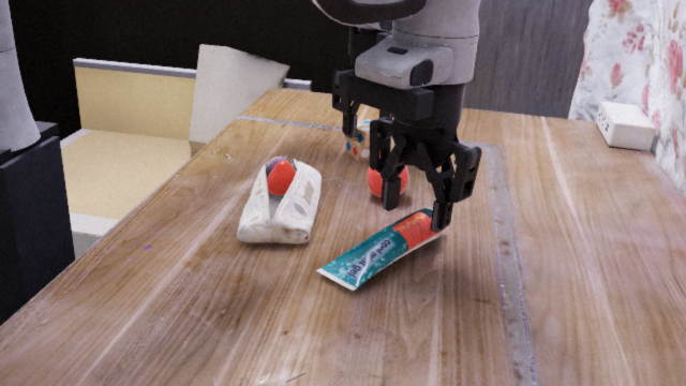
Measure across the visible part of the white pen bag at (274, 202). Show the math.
True size ≈ 8.5 cm
Opposite edges: (250, 196), (316, 213)
Size in the image = √((316 - 250)² + (213 - 196)²) = 68 px
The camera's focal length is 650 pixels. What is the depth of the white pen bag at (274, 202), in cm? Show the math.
Depth = focal length × true size / size in the image = 650 × 8.5 / 68 = 81.2 cm
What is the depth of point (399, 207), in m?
0.865
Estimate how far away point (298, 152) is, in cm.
103.0
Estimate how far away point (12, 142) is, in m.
0.942
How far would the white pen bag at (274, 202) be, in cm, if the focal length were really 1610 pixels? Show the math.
Depth = focal length × true size / size in the image = 1610 × 8.5 / 68 = 201.2 cm
